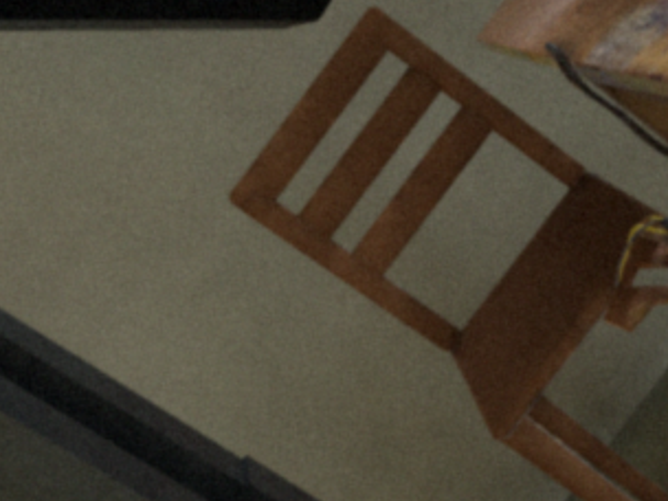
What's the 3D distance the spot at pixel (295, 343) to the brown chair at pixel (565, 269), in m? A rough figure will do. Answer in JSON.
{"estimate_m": 0.7}
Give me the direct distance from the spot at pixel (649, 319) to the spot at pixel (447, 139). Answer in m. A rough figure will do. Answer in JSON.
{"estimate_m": 0.7}
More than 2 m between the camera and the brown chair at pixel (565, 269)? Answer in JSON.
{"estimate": false}
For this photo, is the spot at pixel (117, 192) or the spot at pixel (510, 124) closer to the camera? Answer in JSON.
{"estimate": "spot at pixel (510, 124)"}
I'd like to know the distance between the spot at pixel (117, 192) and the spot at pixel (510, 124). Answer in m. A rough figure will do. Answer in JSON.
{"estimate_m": 0.7}
